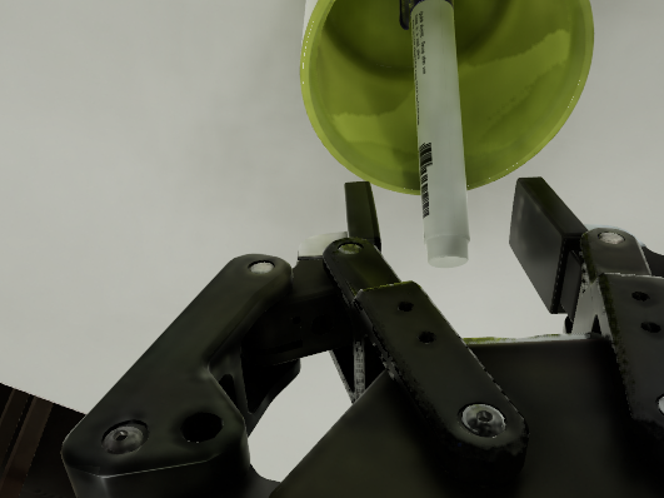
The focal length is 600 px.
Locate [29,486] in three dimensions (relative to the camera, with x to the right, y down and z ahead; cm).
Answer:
(-74.9, 58.7, 149.4)

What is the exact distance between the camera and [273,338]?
122mm

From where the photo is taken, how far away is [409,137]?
0.746ft

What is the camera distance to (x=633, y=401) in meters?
0.078

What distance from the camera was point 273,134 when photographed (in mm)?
298

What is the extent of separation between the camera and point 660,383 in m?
0.080

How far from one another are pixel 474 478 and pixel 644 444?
0.022 meters

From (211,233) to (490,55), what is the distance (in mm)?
174

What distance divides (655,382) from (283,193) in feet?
0.836

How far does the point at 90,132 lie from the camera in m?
0.297

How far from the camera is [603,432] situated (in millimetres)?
82

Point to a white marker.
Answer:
(433,19)

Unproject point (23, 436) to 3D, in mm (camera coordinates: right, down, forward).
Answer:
(-531, 322, 1041)

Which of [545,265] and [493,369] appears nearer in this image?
[493,369]

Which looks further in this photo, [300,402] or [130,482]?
[300,402]

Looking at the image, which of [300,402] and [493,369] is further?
[300,402]

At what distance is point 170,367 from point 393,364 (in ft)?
0.114

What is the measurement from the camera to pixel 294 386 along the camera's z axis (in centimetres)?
42.8
